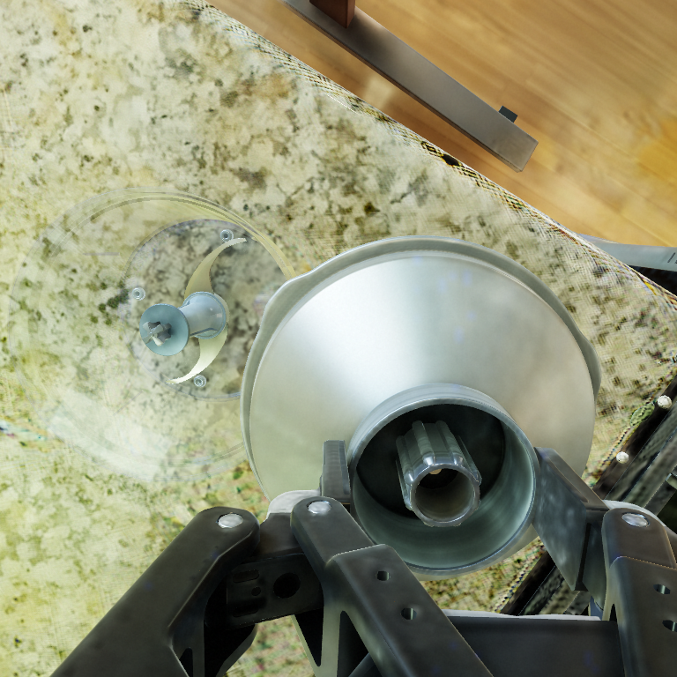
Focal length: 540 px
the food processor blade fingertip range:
16.4 centimeters
